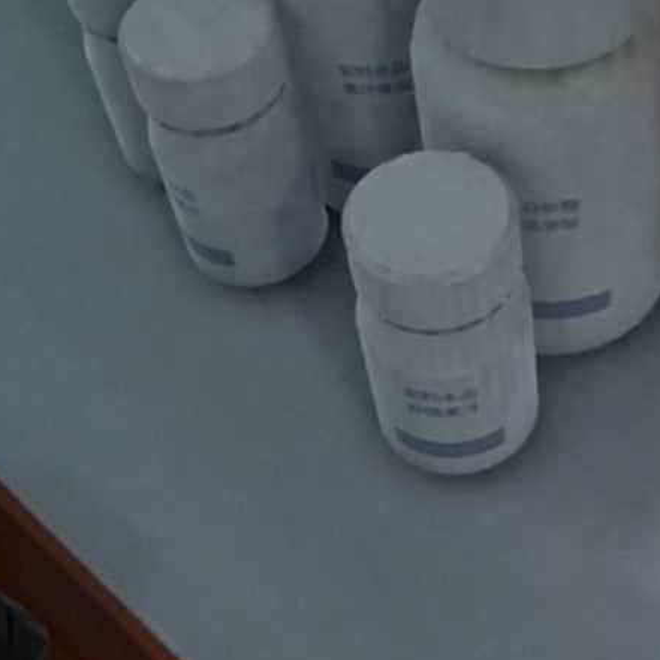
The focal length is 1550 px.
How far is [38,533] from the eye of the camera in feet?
0.979

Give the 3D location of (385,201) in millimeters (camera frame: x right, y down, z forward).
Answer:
(9, -21, 254)

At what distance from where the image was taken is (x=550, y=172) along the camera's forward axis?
10.17 inches

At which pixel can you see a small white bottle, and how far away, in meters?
(231,213), 0.303 meters

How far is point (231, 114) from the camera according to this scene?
0.928ft

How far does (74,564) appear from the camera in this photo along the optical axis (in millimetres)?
293

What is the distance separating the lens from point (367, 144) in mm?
307

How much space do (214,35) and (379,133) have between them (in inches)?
1.60

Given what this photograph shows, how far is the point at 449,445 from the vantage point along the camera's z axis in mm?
280

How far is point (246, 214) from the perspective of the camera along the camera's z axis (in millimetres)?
303

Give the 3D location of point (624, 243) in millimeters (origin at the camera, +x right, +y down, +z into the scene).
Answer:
(54, -16, 279)

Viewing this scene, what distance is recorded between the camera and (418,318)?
0.824 feet
